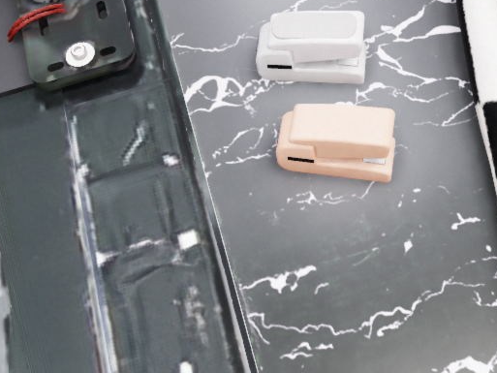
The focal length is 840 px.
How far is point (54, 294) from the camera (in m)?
0.48
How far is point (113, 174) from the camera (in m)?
0.52
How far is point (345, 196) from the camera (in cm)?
48.4
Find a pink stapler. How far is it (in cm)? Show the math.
Pixel: (319, 131)
Opposite edges: (278, 132), (395, 146)
Size in the image = √((395 − 278)² + (146 − 132)²) = 118 px
Actual size ≈ 6.8 cm
Depth = focal length × actual size / size in the image = 840 × 6.8 / 118 = 48.4 cm
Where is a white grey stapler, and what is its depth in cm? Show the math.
Pixel: (314, 49)
Opposite edges: (256, 47), (366, 47)
Size in the image = 366 − 256 = 110 px
Actual size ≈ 6.9 cm
Depth = focal length × actual size / size in the image = 840 × 6.9 / 110 = 52.7 cm
